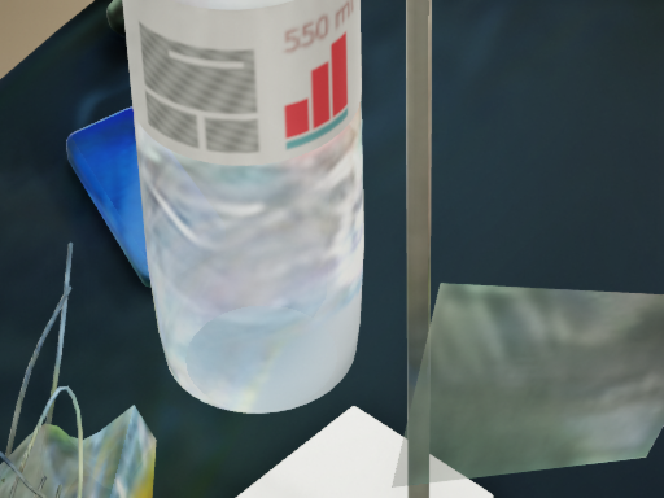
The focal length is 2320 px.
I want to know how far the clear water bottle located at (219, 169) is from the camera. [cm]
Answer: Somewhere near 64.4 cm.
how far away is point (269, 129) from the camera in this shot
[cm]
Answer: Depth: 63.5 cm.
how far is the clear water bottle located at (219, 169) from point (269, 129) in real life
[cm]
Answer: About 2.0 cm.
